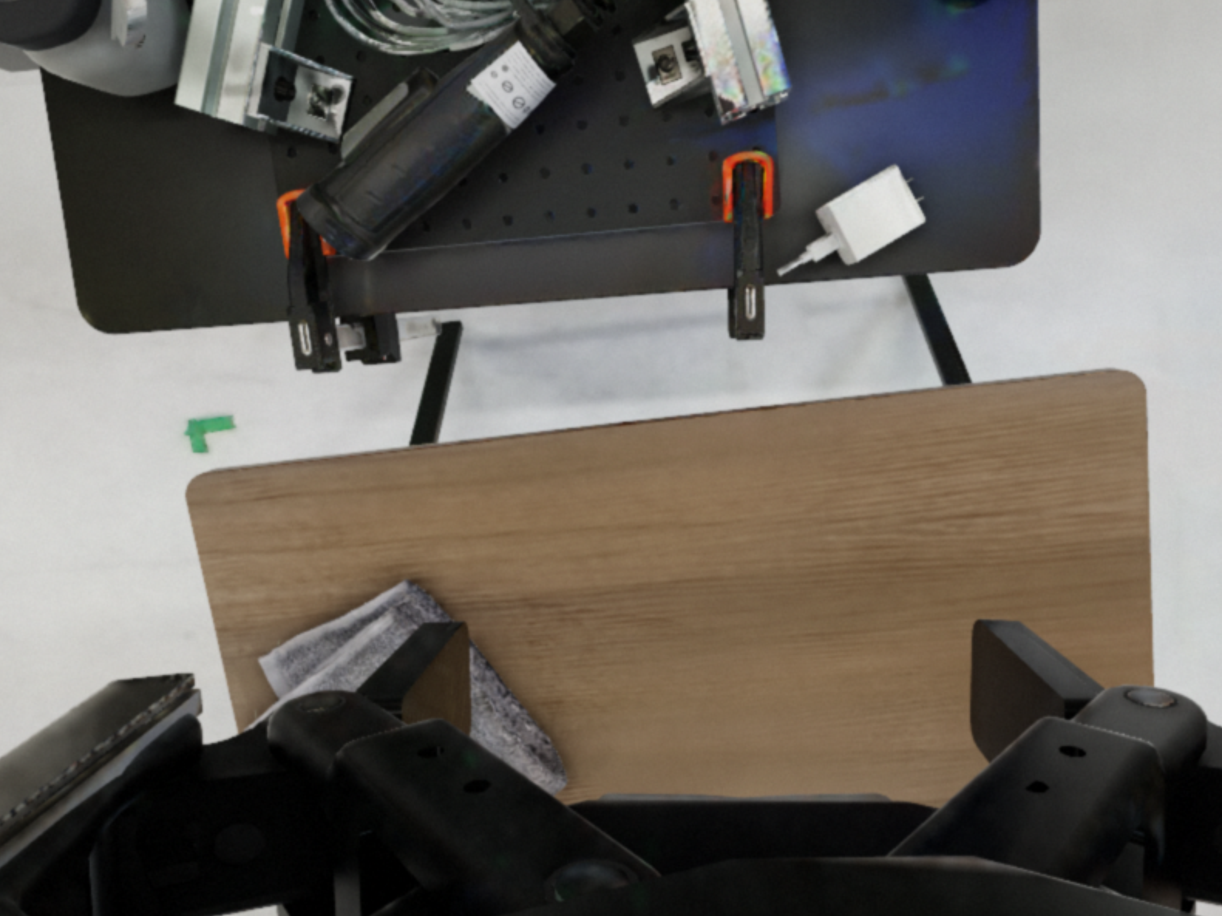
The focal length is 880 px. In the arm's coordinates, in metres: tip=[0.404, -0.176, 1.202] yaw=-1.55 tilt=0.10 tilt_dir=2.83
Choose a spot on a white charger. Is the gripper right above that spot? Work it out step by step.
White charger: pixel (856, 213)
Where the gripper would land: (709, 325)
Error right in the image ≈ 0.083 m
Error up in the image ≈ 0.103 m
Image right, in the arm's axes = (cos(yaw), sin(yaw)) = (cos(-1.55), sin(-1.55)) = (0.021, -1.000)
Image up, in the arm's axes = (-sin(yaw), cos(yaw)) = (1.000, 0.021)
Move = error right × image right + error up × image up = 0.083 × (0.021, -1.000) + 0.103 × (1.000, 0.021) = (0.105, -0.081) m
Goal = tip + move = (0.404, -0.176) + (0.105, -0.081) = (0.509, -0.257) m
Length of the move = √(0.105² + (-0.081)²) = 0.133 m
Lined up (within 0.02 m)? 0.133 ≥ 0.02, so no
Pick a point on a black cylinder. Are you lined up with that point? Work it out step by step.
Black cylinder: pixel (343, 210)
Where the gripper would land: (709, 325)
Error right in the image ≈ -0.203 m
Error up in the image ≈ 0.104 m
Image right, in the arm's axes = (cos(yaw), sin(yaw)) = (cos(-1.55), sin(-1.55)) = (0.021, -1.000)
Image up, in the arm's axes = (-sin(yaw), cos(yaw)) = (1.000, 0.021)
Move = error right × image right + error up × image up = -0.203 × (0.021, -1.000) + 0.104 × (1.000, 0.021) = (0.100, 0.205) m
Goal = tip + move = (0.404, -0.176) + (0.100, 0.205) = (0.504, 0.029) m
Length of the move = √(0.100² + 0.205²) = 0.228 m
Lined up (within 0.02 m)? 0.228 ≥ 0.02, so no
